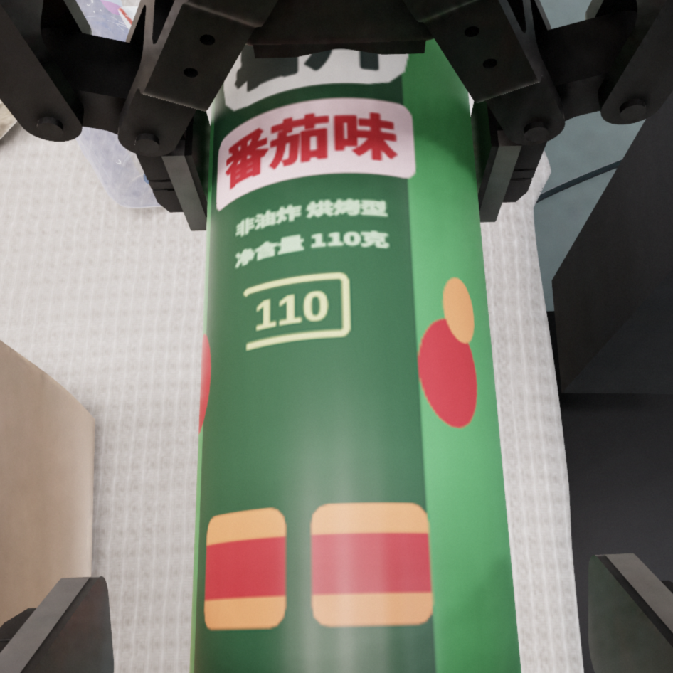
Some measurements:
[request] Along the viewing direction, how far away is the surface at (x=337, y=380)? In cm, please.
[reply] About 14.7 centimetres from the camera.
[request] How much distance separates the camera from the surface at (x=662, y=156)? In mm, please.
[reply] Roughly 615 millimetres.
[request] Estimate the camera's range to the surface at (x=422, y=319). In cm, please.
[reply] Its depth is about 15.5 centimetres.
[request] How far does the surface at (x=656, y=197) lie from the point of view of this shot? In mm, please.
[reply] It's about 627 millimetres away.
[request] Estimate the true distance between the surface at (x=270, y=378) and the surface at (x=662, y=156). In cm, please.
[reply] Around 55.5 centimetres, point to point.
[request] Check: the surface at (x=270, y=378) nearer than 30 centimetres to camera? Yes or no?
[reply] yes
